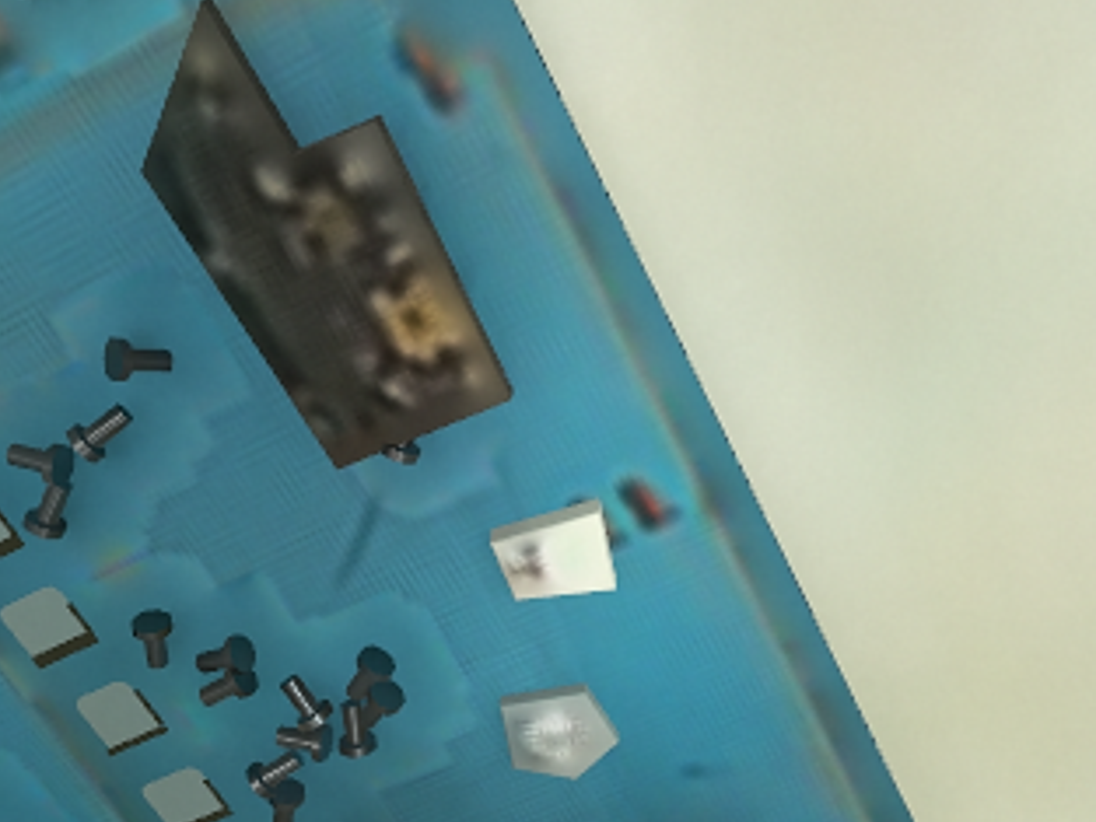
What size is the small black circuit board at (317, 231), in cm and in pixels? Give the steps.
Real size ≈ 2.7 cm
Edge pixels: (189, 35), (445, 426)
Apparent size = √((445 − 189)² + (426 − 35)²) = 467 px
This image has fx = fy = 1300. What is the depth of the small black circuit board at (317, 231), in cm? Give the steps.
Depth = focal length × real size ÷ apparent size = 1300 × 2.7 ÷ 467 = 7.5 cm
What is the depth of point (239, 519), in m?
0.087
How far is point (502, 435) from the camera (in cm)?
8.4
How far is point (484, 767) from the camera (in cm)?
9.6
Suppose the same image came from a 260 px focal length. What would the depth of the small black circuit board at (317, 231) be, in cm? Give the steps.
Depth = focal length × real size ÷ apparent size = 260 × 2.7 ÷ 467 = 1.5 cm
